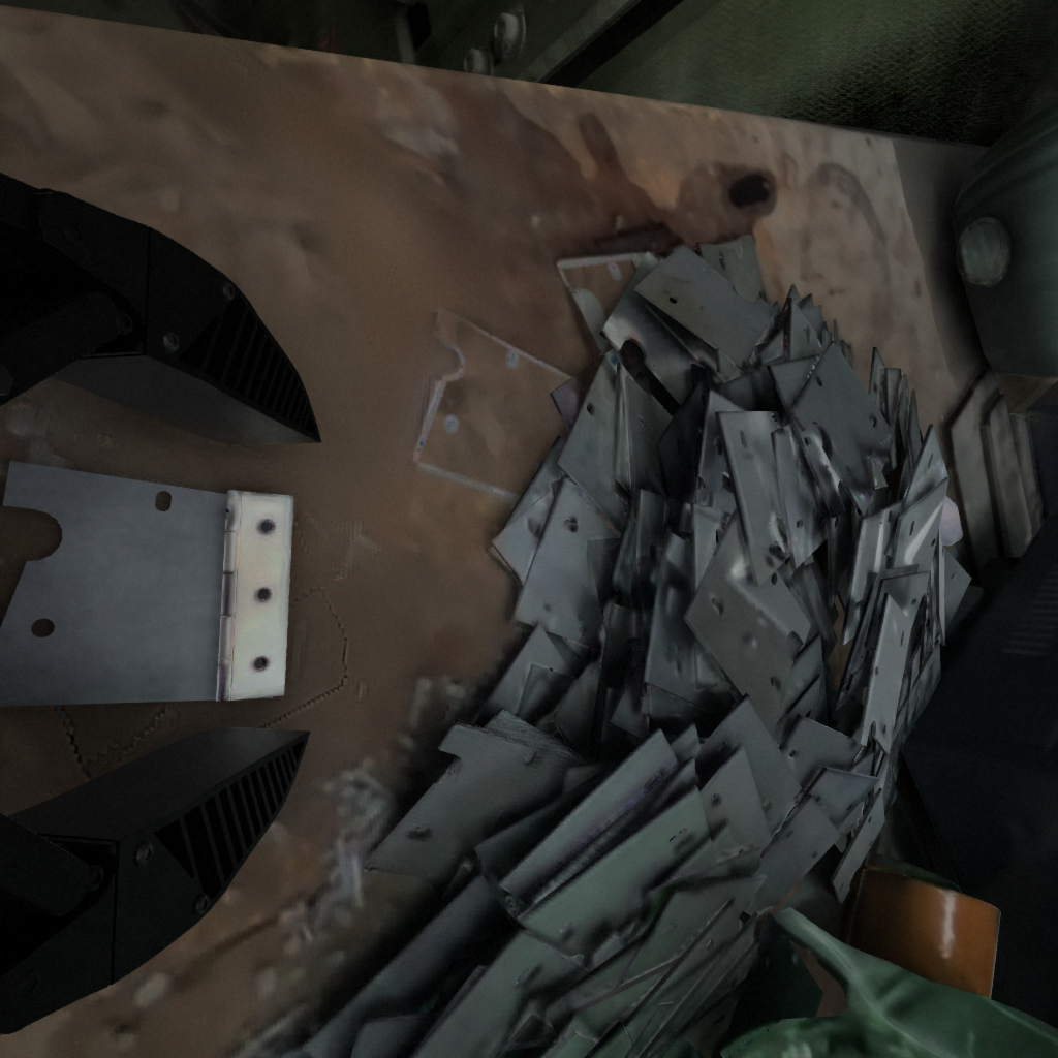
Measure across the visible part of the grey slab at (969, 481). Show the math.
True size ≈ 16.5 cm
Edges: (969, 572), (970, 385)
Size in pixels = √((970 - 969)² + (572 - 385)²) = 187 px
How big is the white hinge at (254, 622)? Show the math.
True size ≈ 5.8 cm
Edges: (250, 698), (261, 492)
Size in pixels = √((261 - 250)² + (698 - 492)²) = 206 px
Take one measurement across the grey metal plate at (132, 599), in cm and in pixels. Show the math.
True size ≈ 5.7 cm
Edges: (115, 702), (119, 477)
Size in pixels = √((119 - 115)² + (702 - 477)²) = 225 px
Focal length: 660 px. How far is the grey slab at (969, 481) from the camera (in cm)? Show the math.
Distance = focal length × true size / size in pixels = 660 × 16.5 / 187 = 58.2 cm
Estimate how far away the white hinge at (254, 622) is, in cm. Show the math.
Distance = focal length × true size / size in pixels = 660 × 5.8 / 206 = 18.6 cm
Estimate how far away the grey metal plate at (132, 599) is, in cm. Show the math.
Distance = focal length × true size / size in pixels = 660 × 5.7 / 225 = 16.7 cm
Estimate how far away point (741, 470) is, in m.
0.257
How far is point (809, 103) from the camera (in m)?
0.551
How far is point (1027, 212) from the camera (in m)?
0.487
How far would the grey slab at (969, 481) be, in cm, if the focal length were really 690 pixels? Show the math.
Distance = focal length × true size / size in pixels = 690 × 16.5 / 187 = 60.9 cm
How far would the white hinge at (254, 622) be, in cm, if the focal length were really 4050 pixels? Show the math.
Distance = focal length × true size / size in pixels = 4050 × 5.8 / 206 = 114.0 cm
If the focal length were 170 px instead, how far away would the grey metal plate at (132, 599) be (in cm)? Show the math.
Distance = focal length × true size / size in pixels = 170 × 5.7 / 225 = 4.3 cm
